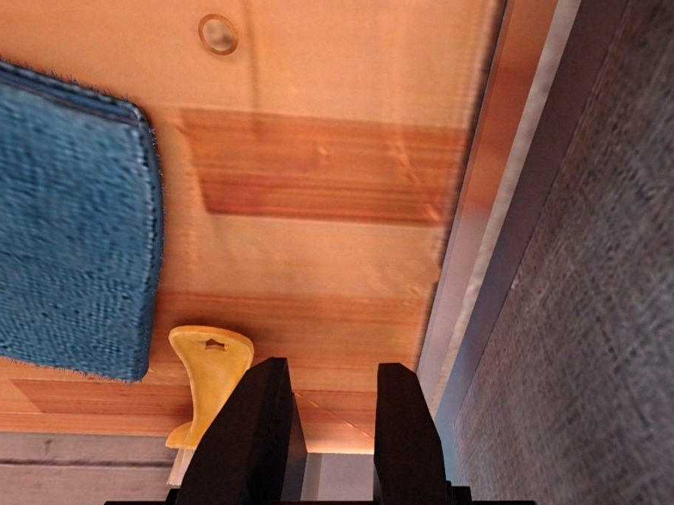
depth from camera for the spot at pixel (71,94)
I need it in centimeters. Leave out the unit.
9.8

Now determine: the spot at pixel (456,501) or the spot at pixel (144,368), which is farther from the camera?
spot at pixel (144,368)

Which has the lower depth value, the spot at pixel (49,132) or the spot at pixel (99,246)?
spot at pixel (49,132)

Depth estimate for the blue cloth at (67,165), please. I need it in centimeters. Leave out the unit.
10.6

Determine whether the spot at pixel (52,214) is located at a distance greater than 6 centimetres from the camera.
Yes

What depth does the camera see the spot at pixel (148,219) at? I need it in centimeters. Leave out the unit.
11.6

